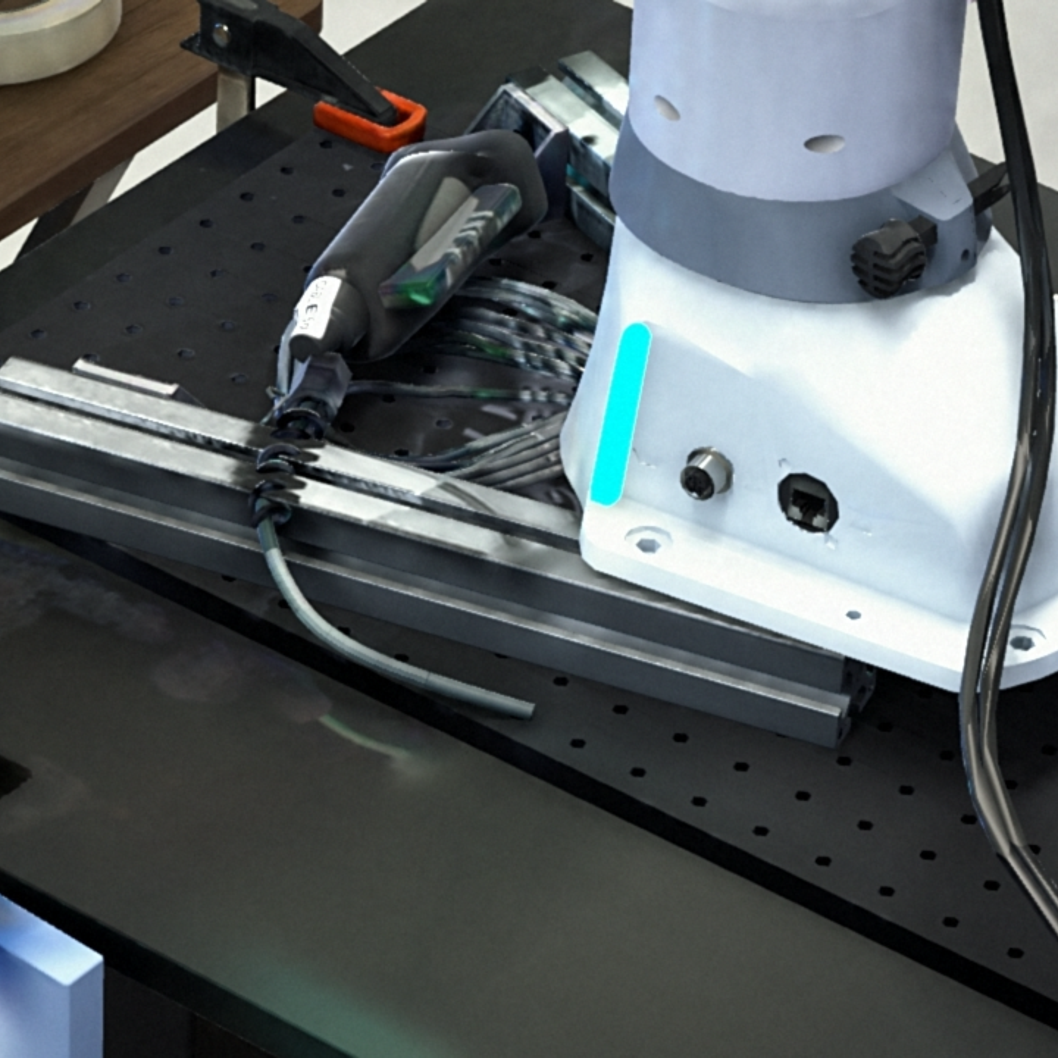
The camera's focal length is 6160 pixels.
The real-world width of the dark grey handheld controller near (x=476, y=203) is close to 0.05 m.
